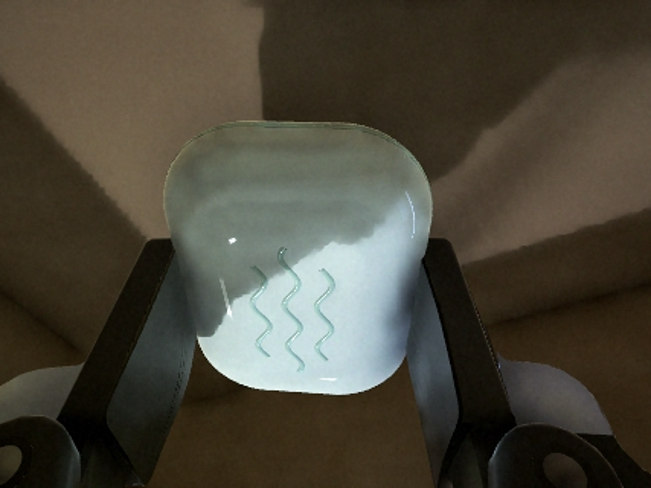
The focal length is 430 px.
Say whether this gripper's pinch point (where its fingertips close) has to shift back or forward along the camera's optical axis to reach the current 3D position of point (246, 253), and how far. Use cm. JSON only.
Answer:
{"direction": "back", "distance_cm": 2.1}

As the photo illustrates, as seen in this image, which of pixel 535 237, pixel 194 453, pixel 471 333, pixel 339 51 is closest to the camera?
pixel 471 333

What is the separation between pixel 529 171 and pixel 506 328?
0.060 metres

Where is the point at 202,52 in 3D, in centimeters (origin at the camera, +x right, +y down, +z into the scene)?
(-2.8, -4.3, 9.5)

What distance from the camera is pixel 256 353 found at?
8.1cm

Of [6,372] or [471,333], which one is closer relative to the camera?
[471,333]

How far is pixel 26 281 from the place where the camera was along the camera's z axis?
0.457 feet

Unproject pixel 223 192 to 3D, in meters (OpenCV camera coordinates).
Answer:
(-0.015, -0.007, 0.062)

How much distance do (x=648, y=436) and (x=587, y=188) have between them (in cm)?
6.6

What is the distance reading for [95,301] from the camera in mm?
145

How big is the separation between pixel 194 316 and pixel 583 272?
0.395 feet

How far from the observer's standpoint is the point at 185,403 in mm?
186

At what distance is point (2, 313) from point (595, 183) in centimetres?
18.5

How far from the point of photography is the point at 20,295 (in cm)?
14.3

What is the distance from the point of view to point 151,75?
0.098 meters

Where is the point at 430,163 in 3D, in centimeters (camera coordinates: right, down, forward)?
(2.8, -2.1, 11.3)

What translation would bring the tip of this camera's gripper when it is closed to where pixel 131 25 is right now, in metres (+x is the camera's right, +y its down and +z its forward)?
(-0.037, -0.052, 0.004)

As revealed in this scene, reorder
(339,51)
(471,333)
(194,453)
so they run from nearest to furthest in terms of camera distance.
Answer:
(471,333), (339,51), (194,453)

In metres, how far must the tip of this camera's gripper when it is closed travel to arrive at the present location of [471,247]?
0.066

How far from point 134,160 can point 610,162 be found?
12.4cm

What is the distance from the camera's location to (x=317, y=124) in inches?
2.55

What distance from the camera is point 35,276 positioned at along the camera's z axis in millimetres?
138

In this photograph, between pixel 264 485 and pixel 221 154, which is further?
pixel 264 485

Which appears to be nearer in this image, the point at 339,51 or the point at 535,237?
the point at 339,51

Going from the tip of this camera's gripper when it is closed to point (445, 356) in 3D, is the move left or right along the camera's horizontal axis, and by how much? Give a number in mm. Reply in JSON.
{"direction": "right", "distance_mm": 21}

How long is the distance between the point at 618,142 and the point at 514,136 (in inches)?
1.04

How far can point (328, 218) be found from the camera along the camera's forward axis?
0.204ft
